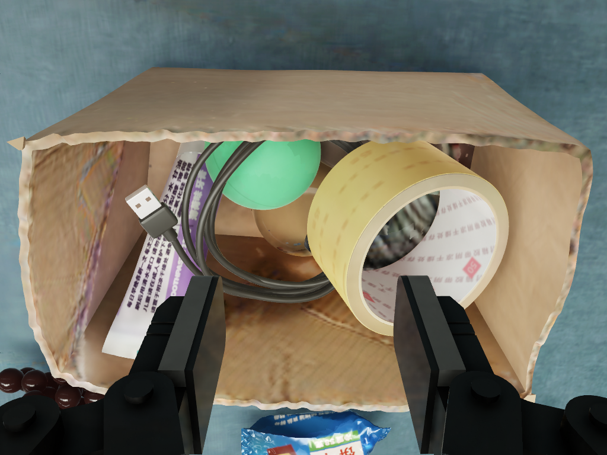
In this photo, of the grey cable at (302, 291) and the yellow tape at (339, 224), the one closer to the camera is the yellow tape.
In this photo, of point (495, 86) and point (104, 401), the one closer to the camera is point (104, 401).
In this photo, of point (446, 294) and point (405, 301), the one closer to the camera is point (405, 301).
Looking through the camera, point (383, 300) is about 309 millimetres away.
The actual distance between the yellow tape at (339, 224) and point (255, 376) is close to 93 millimetres.
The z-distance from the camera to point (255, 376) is 298 millimetres.
